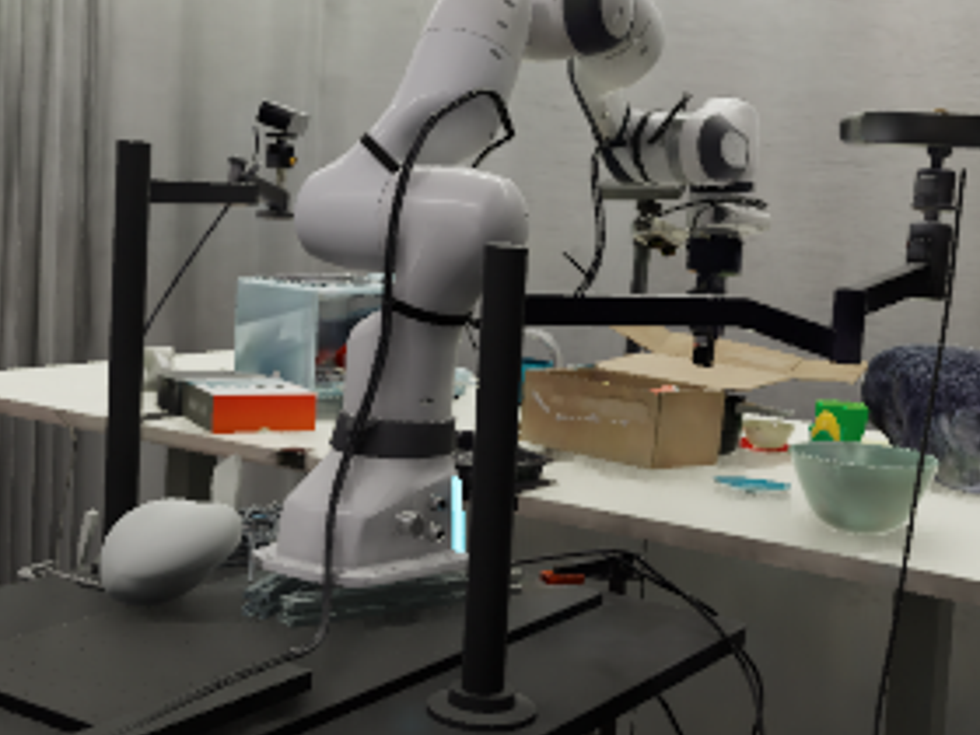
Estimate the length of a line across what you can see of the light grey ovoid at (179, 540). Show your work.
Actual size ≈ 14.3 cm
Endpoints: (102, 582), (240, 508)
Size in pixels = √((240 − 102)² + (582 − 508)²) = 157 px
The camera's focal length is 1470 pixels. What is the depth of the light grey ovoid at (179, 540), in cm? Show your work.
Distance from the camera = focal length × actual size ÷ size in pixels = 1470 × 14.3 ÷ 157 = 133.9 cm
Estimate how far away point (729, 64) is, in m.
2.87
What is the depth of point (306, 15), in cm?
348.3
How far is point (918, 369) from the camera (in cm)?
201.4
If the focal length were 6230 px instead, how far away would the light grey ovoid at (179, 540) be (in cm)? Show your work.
Distance from the camera = focal length × actual size ÷ size in pixels = 6230 × 14.3 ÷ 157 = 567.4 cm
